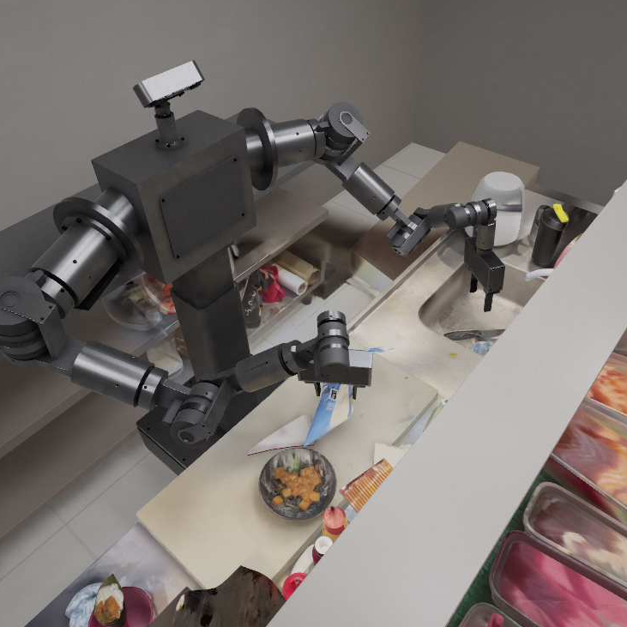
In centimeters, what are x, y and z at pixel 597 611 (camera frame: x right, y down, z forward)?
(36.9, 38.8, 71.7)

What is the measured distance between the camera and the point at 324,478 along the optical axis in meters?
1.26

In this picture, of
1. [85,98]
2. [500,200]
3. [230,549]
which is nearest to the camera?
[230,549]

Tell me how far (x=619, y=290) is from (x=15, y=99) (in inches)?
79.67

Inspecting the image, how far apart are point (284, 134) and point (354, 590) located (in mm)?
1196

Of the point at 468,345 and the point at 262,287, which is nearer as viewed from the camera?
the point at 468,345

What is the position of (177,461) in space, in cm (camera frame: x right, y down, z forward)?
(-47.5, 51.8, 193.4)

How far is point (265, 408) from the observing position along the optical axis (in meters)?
1.44

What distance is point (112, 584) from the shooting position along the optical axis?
41.66 inches

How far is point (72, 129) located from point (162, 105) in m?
1.17

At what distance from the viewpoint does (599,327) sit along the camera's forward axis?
810 mm

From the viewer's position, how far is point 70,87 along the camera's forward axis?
6.859ft

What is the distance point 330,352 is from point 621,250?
52.6 centimetres

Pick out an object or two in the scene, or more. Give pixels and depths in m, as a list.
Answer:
- black bottle (548,232): 1.771 m
- dark mixing bowl (292,512): 1.223 m

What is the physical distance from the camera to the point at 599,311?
83.3 centimetres

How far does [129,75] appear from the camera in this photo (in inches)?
88.74

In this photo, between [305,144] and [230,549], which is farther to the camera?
[305,144]

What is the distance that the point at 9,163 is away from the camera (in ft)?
6.68
